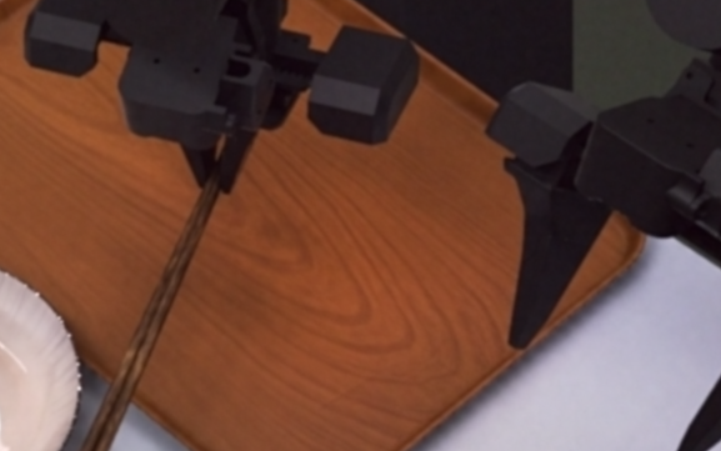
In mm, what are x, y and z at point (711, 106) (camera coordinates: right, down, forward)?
(139, -47, 1491)

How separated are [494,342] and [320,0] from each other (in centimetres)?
25.1

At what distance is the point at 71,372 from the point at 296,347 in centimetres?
11.6

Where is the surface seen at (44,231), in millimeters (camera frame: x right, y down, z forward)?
(-163, 3, 1933)

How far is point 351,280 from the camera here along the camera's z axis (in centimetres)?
190.3

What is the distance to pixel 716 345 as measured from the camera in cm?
187.1

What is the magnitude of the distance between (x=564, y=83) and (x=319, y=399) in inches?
17.85

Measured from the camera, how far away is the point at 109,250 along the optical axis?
1923 millimetres

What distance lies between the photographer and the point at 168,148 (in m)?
1.965

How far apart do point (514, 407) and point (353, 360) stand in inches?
3.34

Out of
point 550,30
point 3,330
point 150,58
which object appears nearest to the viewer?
point 150,58

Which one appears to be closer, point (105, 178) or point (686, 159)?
point (686, 159)

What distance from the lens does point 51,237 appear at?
1930mm

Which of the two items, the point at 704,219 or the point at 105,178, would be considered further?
the point at 105,178

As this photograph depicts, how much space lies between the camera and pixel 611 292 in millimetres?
1895

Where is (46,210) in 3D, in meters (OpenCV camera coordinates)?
(-0.162, -0.008, 1.942)

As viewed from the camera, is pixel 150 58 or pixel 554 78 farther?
pixel 554 78

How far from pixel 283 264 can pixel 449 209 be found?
91 mm

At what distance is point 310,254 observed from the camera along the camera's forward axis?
6.284 feet

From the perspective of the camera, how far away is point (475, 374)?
1862 mm

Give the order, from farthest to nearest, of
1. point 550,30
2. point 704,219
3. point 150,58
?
point 550,30 → point 150,58 → point 704,219

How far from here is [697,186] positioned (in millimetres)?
1435

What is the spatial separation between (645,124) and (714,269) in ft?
1.468
